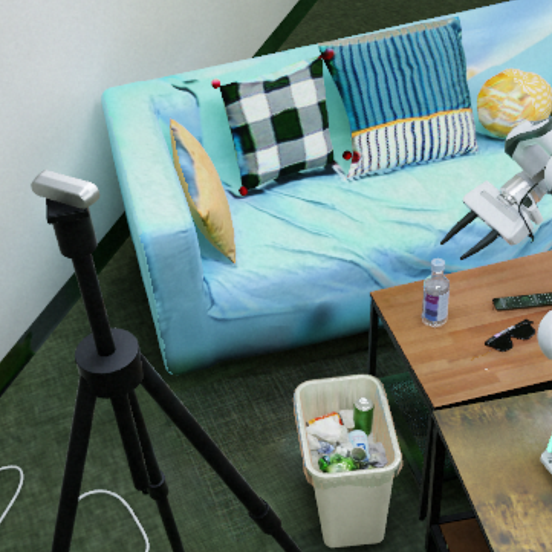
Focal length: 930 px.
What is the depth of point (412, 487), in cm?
265.1
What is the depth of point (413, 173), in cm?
301.7
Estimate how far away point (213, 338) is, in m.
2.88
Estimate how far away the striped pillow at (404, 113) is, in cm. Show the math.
True size ≈ 42.8 cm
Opposite edges: (388, 30), (414, 161)
Apparent size = sqrt((414 - 388)^2 + (161 - 30)^2) = 134 px
Distance = focal length * true size / apparent size = 930 * 42.8 / 134 = 297.0 cm
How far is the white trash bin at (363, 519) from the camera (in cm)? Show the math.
True size ≈ 45.9 cm
Opposite edges: (337, 376), (367, 544)
Apparent size = sqrt((367 - 337)^2 + (544 - 376)^2) = 171 px
Distance = focal length * true size / apparent size = 930 * 45.9 / 171 = 249.6 cm
